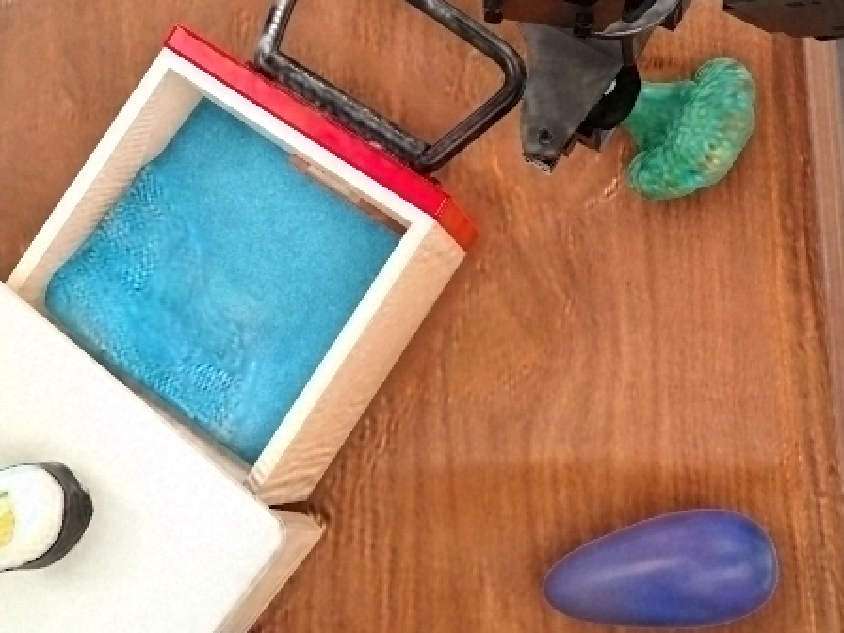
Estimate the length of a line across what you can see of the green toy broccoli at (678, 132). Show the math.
Physical span ≈ 4.2 cm
Edges: (638, 145), (753, 110)
Apparent span = √((753 − 638)² + (145 − 110)²) = 120 px
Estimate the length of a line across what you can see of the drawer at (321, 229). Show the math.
Physical span ≈ 13.0 cm
Edges: (127, 101), (433, 303)
Apparent span = √((433 − 127)² + (303 − 101)²) = 367 px
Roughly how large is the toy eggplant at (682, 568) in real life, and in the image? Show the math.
Physical span ≈ 7.6 cm
Edges: (552, 568), (778, 568)
Apparent span = 778 − 552 = 226 px
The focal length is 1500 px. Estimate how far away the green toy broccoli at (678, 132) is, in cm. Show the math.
Distance from the camera = focal length × physical span ÷ apparent span = 1500 × 4.2 ÷ 120 = 52.5 cm
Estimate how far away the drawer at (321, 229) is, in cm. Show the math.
Distance from the camera = focal length × physical span ÷ apparent span = 1500 × 13.0 ÷ 367 = 53.1 cm
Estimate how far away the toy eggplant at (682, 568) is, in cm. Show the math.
Distance from the camera = focal length × physical span ÷ apparent span = 1500 × 7.6 ÷ 226 = 50.4 cm
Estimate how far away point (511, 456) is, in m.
0.551
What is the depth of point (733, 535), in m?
0.498
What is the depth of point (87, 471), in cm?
47.5
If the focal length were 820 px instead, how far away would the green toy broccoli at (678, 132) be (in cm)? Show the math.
Distance from the camera = focal length × physical span ÷ apparent span = 820 × 4.2 ÷ 120 = 28.7 cm
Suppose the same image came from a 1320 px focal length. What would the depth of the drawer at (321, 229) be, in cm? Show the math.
Distance from the camera = focal length × physical span ÷ apparent span = 1320 × 13.0 ÷ 367 = 46.8 cm
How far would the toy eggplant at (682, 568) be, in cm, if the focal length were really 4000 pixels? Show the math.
Distance from the camera = focal length × physical span ÷ apparent span = 4000 × 7.6 ÷ 226 = 134.5 cm
